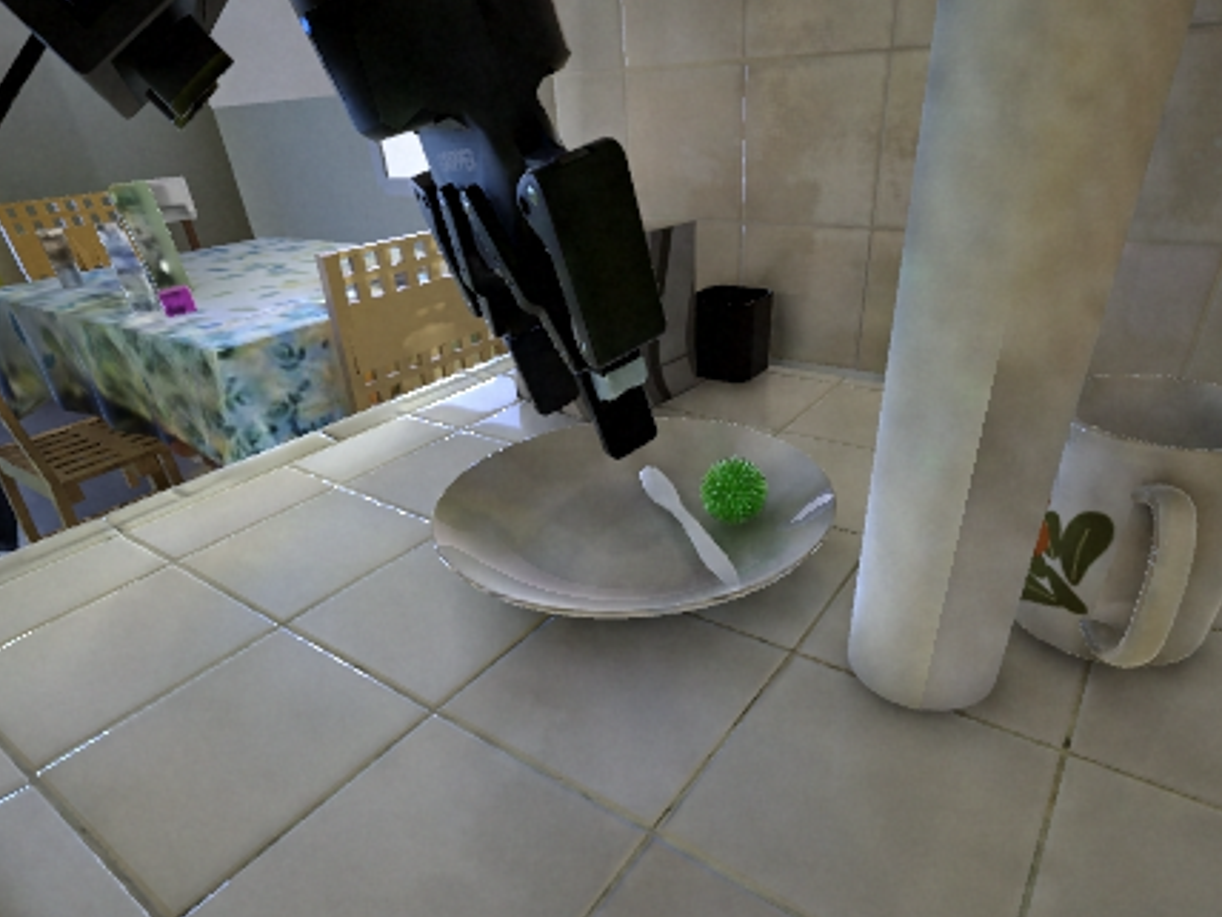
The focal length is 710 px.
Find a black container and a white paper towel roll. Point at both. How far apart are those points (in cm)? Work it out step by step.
Black container: pixel (738, 341), depth ≈ 58.7 cm
White paper towel roll: pixel (1023, 124), depth ≈ 17.8 cm
Difference in the image plane ≈ 7.5 cm
Depth difference = 58.7 - 17.8 = 40.9 cm
Straight-line distance = sqrt(difference in the image plane^2 + depth difference^2) = sqrt(7.5^2 + 40.9^2) = 41.6 cm
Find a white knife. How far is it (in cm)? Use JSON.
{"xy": [655, 487], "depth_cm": 42.8}
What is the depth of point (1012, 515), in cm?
23.7
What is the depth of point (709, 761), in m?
0.272
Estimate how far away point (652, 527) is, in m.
0.406
